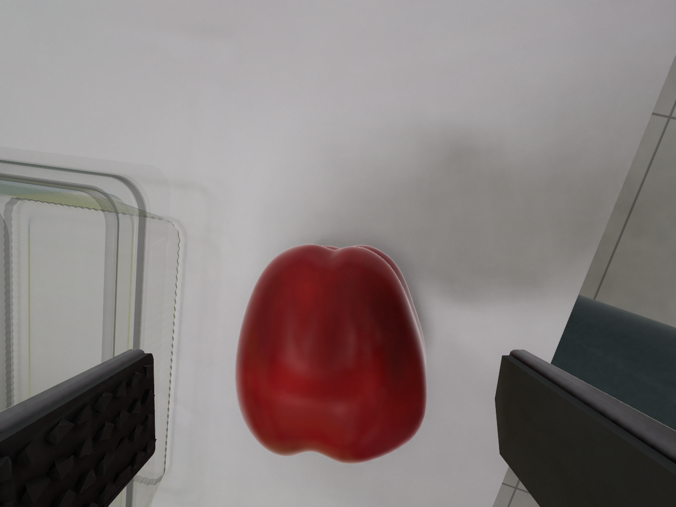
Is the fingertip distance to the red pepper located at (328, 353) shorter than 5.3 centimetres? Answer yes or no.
Yes
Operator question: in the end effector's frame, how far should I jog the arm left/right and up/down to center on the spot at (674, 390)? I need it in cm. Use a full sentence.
The sideways and vertical offset from the gripper's axis to the spot at (674, 390) is 21.7 centimetres to the right and 5.5 centimetres down.
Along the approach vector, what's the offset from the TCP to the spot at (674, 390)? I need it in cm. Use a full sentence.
Only counting the approach direction, the spot at (674, 390) is forward of the fingertip plane by 10.7 centimetres.
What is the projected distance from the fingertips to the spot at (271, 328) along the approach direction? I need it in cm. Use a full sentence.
The forward offset of the spot at (271, 328) from the gripper's fingertips along the approach axis is 2.8 centimetres.
